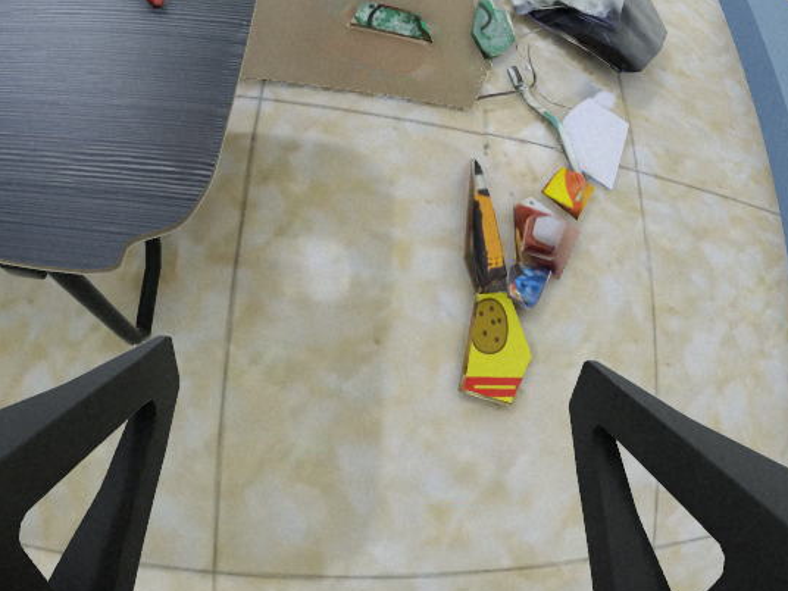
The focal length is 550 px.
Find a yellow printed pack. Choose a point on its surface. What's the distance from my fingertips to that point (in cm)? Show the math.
Where the fingertips would meet: pixel (378, 373), depth ~ 11.6 cm
Yellow printed pack: pixel (491, 318), depth ~ 54.6 cm
Ahead = object depth - fingertip depth = 54.6 - 11.6 = 43.0 cm
Right of the fingertips ~ 11.8 cm
Down from the fingertips ~ 0.9 cm
Straight-line distance = sqrt(ahead**2 + right**2 + down**2) = sqrt(43.0**2 + 11.8**2 + 0.9**2) = 44.6 cm
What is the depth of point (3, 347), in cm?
43.8
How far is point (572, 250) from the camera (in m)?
0.60
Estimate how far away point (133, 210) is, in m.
0.25
